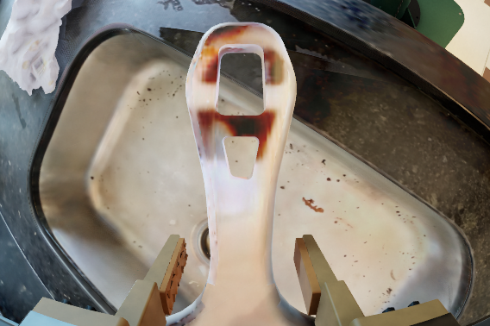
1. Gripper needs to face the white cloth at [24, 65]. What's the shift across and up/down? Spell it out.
Left by thirty-three centimetres, then up by twelve centimetres.
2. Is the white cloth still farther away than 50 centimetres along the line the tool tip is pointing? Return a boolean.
False
